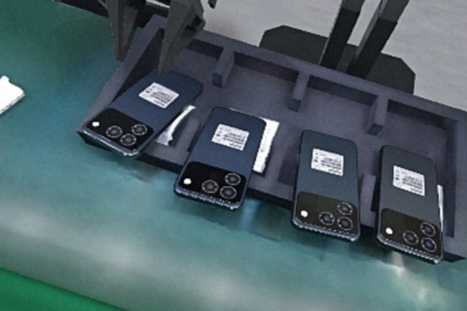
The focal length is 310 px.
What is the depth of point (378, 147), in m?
0.432
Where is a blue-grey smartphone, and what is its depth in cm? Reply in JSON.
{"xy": [212, 159], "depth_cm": 36.1}
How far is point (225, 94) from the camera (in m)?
0.445
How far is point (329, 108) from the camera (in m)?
0.451
